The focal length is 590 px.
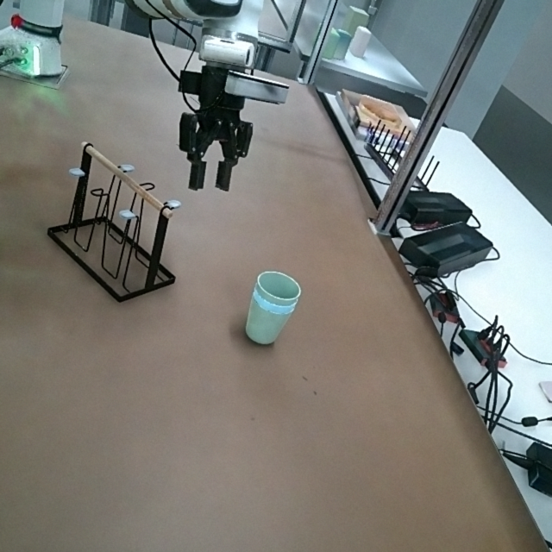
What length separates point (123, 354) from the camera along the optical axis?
3.018ft

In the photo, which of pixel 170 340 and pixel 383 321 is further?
pixel 383 321

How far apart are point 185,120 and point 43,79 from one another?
39.21 inches

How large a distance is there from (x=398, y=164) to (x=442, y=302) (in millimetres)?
865

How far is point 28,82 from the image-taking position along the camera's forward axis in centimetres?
163.6

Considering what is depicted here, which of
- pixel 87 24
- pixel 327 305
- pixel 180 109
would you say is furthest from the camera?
pixel 87 24

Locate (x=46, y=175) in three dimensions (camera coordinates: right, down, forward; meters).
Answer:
(-0.500, -0.218, 1.272)

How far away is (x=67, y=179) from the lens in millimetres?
1286

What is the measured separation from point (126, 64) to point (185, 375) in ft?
4.778

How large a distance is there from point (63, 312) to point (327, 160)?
1135 millimetres

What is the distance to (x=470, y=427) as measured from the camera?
1.030 m

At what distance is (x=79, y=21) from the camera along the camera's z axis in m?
2.239

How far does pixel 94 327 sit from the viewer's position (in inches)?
37.29

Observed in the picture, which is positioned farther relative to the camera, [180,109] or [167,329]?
[180,109]

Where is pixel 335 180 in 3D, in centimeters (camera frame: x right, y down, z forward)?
(17.7, -28.6, 175.8)

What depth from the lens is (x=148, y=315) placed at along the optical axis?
101.2 centimetres

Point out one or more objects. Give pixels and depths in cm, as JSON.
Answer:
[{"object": "big adapter", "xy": [542, 479], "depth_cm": 95.4}, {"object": "power supply", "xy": [439, 254], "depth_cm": 146.0}, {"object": "hub", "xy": [448, 299], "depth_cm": 133.3}, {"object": "green cup", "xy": [260, 329], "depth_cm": 101.5}, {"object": "black wire rack", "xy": [84, 164], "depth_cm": 107.5}]

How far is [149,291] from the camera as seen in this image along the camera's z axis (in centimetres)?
105.9
